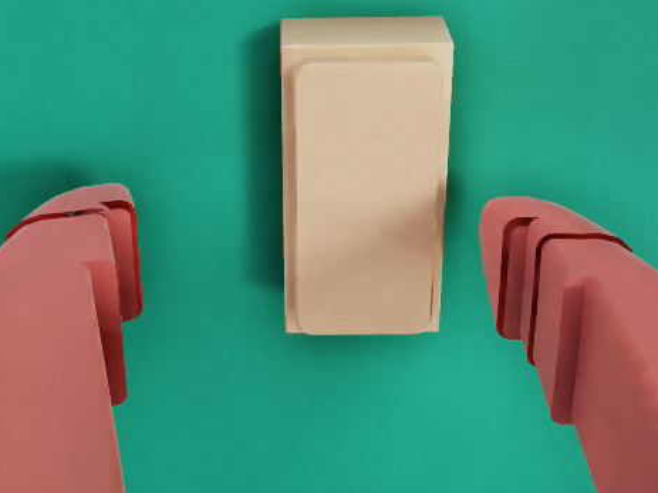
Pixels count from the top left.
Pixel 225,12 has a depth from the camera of 0.10 m.
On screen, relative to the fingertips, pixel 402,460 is lower.
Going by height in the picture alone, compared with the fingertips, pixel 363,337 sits lower.
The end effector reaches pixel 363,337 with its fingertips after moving 0.01 m right, 0.02 m down and 0.01 m forward.
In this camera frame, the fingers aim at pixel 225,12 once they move up.
